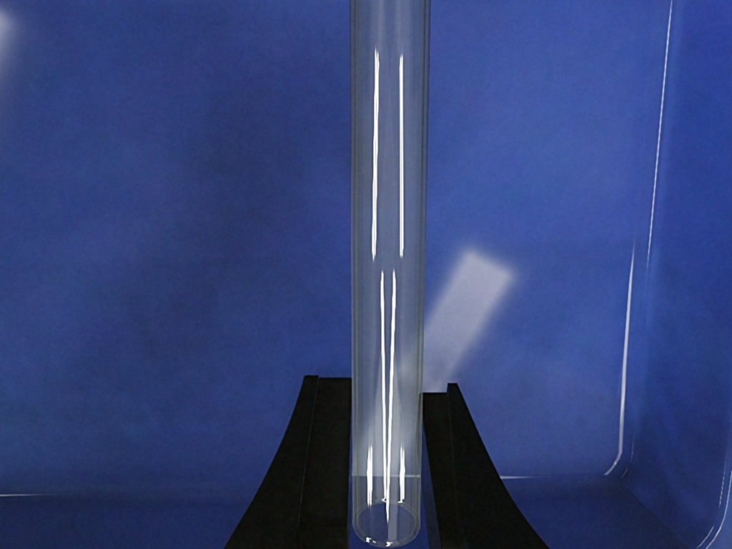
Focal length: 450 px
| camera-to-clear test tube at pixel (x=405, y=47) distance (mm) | 98 |
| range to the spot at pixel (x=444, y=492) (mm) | 102 |
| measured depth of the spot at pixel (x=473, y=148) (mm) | 154 |
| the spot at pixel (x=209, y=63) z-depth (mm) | 149 |
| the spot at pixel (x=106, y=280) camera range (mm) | 160 |
